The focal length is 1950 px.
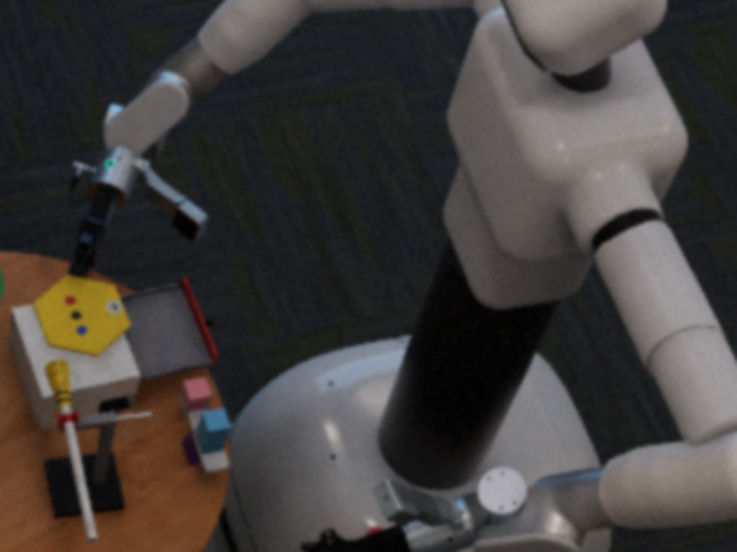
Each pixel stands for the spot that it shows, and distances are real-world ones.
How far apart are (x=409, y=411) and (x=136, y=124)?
1.892 feet

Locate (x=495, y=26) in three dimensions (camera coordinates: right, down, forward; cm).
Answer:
(14.8, -29.1, 229.4)

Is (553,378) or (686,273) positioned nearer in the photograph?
(686,273)

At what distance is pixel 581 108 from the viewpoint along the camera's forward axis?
2233mm

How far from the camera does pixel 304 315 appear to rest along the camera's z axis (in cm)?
364.1

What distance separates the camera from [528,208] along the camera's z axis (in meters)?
2.267

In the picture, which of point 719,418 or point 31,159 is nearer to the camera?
point 719,418

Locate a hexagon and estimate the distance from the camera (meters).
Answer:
(66, 315), 2.500 meters

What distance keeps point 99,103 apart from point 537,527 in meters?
1.936

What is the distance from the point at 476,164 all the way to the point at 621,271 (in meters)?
0.286

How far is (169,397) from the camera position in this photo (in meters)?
2.566

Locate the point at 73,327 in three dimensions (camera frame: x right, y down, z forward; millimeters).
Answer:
(-380, 66, 2492)

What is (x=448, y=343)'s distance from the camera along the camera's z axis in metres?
2.636

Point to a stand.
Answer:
(108, 478)

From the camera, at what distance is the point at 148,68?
154.07 inches

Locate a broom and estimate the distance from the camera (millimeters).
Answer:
[57, 376], 2330 millimeters

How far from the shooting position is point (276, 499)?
2.980m

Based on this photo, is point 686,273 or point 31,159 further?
point 31,159

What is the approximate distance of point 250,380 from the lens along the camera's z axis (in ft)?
11.591

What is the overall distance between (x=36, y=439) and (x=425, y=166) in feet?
5.188
